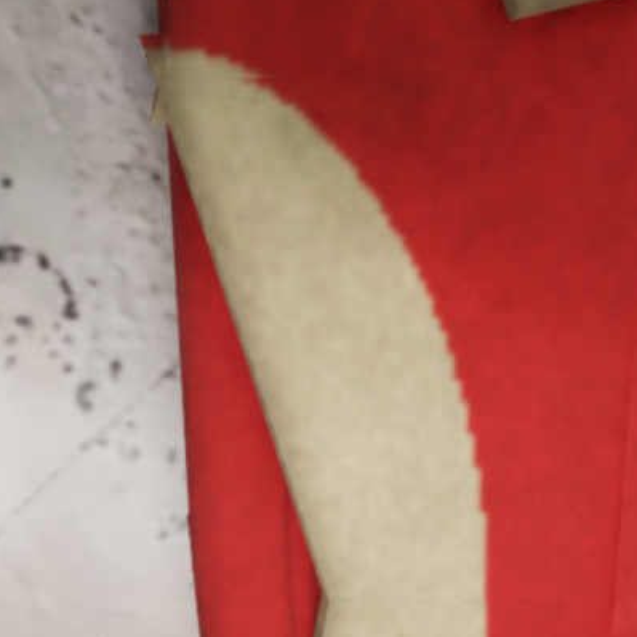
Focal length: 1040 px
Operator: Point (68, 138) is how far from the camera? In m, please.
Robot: 0.139 m
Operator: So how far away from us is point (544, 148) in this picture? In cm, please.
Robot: 12.9 cm
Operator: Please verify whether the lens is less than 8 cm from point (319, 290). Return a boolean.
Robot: false
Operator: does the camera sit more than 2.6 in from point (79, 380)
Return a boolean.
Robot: true
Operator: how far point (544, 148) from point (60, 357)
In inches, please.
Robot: 2.9 in
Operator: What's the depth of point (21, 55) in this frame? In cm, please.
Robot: 13.5 cm
